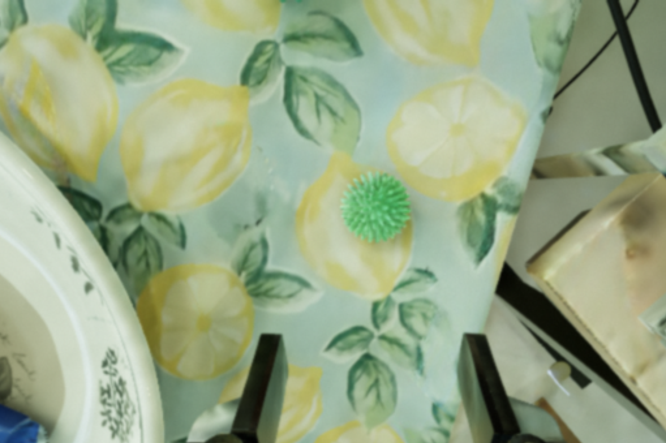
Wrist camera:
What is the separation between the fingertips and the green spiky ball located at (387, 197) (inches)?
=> 3.4 inches.
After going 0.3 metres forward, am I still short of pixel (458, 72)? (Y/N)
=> N.
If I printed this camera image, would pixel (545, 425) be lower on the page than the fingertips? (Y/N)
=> Y.
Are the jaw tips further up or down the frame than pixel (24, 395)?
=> Up.
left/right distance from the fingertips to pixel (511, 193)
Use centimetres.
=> 8.4 centimetres right.
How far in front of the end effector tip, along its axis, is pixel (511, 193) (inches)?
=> 4.5 inches.
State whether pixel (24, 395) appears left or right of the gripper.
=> Left.
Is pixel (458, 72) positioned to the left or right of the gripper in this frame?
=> Right.
